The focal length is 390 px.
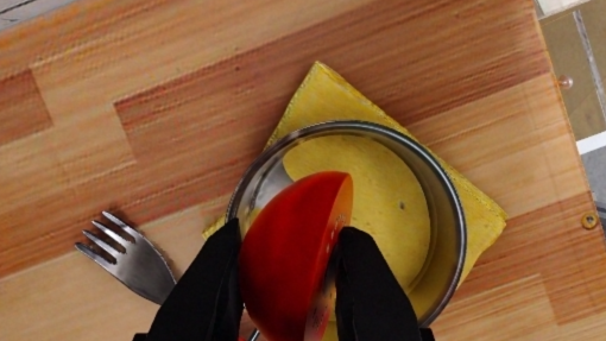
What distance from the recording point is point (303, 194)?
111 mm

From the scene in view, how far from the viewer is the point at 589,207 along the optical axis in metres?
0.192

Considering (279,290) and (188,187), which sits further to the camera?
(188,187)

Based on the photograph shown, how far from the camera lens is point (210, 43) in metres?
0.187

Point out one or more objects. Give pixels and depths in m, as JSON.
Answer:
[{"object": "silver pot", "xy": [252, 194], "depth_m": 0.186}, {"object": "red toy food", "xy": [291, 233], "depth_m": 0.105}, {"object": "fork", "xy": [152, 270], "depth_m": 0.195}]

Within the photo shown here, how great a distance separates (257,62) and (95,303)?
147 mm

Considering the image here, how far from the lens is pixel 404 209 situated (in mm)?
186

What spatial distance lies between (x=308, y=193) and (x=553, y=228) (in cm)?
14.9

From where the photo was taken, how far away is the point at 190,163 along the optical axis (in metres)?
0.193

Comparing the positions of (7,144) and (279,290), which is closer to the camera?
(279,290)

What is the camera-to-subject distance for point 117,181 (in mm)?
194

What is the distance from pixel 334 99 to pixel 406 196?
57 millimetres

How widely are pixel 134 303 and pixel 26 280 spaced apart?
5.6cm

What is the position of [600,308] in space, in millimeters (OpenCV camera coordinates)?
(150, 69, 197)

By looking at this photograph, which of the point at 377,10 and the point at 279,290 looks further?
the point at 377,10

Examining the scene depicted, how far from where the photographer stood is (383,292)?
0.325 feet

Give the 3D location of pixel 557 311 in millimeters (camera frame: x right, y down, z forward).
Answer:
(128, 71, 198)

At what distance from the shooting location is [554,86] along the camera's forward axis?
0.187m
